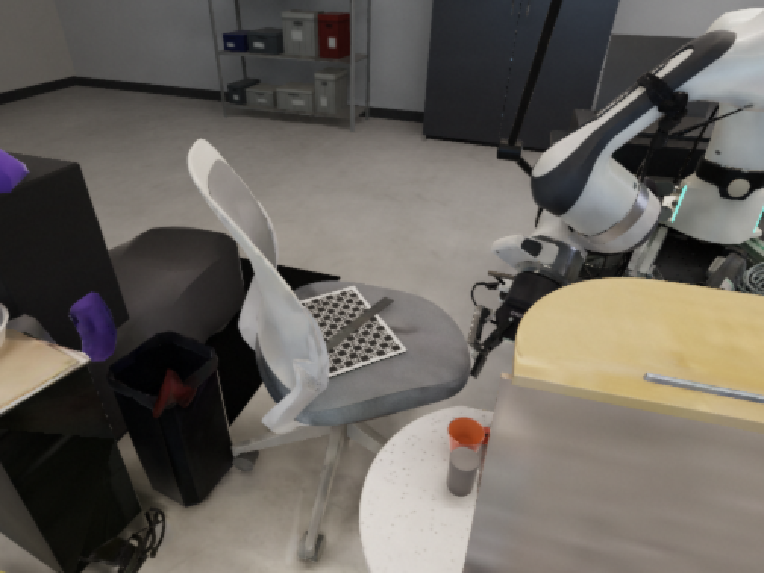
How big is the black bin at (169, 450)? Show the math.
Actual size ≈ 44.5 cm
Edge pixels: (149, 338), (212, 489)
Apparent size = √((212 − 149)² + (489 − 338)²) = 164 px
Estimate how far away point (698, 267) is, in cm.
98.8
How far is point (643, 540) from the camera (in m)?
0.38
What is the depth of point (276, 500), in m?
1.35
